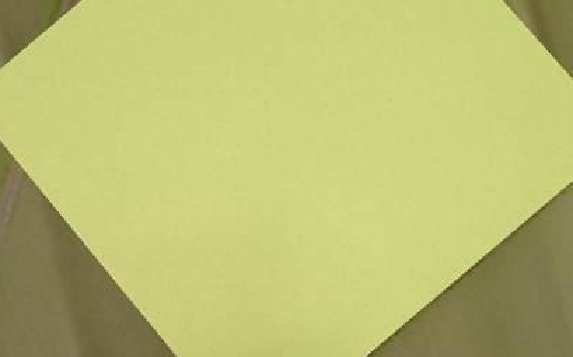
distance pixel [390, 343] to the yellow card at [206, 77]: 52 mm
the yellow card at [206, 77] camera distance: 152 mm
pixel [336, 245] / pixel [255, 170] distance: 18 mm
